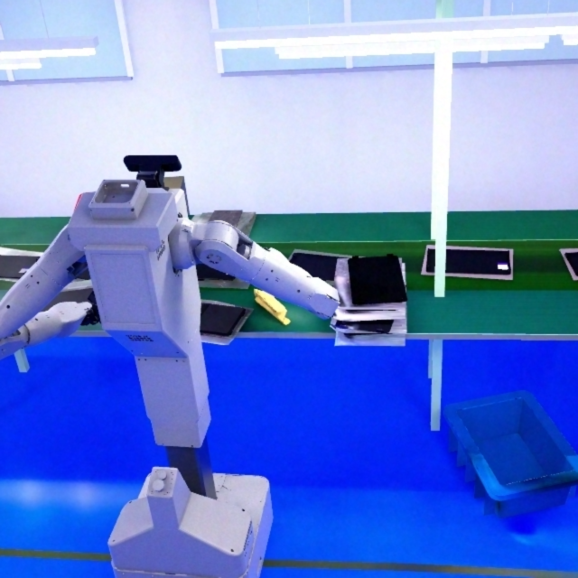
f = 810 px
Of the whitish packaging sheet at [354, 341] and the blue crate at [517, 449], which has the smaller depth? whitish packaging sheet
Need to know the nearer one: the green conveyor belt at [552, 272] or pixel [111, 260]. pixel [111, 260]
What's the length of the vector from the green conveyor belt at [552, 272] to the whitish packaging sheet at [354, 341], in centimeters? Number only. 95
Find the distance between the yellow cloth at [264, 298] and the blue crate at [517, 449]. [centimeters] Number only. 132
Between the yellow cloth at [264, 298] and pixel [223, 524], which is further from where the shot was taken? yellow cloth at [264, 298]
